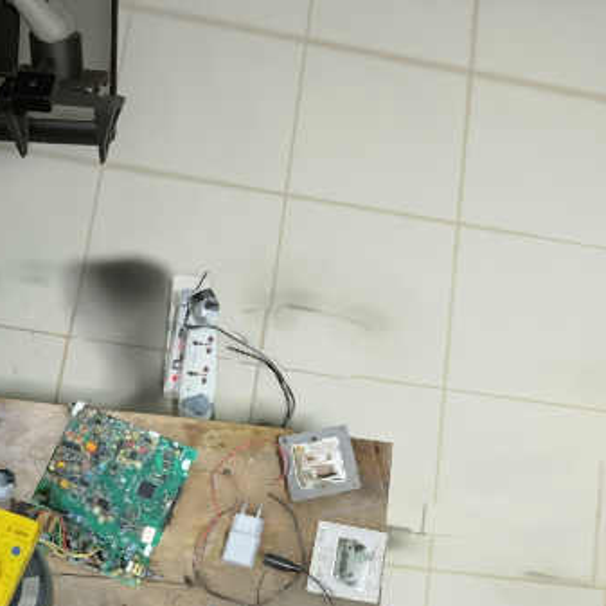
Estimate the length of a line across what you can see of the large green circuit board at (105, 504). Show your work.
True size ≈ 18.1 cm
Endpoints: (80, 566), (138, 427)
Size in the image = √((138 − 80)² + (566 − 427)²) = 151 px
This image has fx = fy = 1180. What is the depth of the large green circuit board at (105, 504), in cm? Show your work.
Depth = focal length × true size ÷ size in the image = 1180 × 18.1 ÷ 151 = 141.4 cm
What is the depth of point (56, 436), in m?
1.451
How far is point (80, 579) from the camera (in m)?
1.412
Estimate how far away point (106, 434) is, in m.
1.454
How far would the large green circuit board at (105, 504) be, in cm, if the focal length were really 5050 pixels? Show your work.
Depth = focal length × true size ÷ size in the image = 5050 × 18.1 ÷ 151 = 605.3 cm
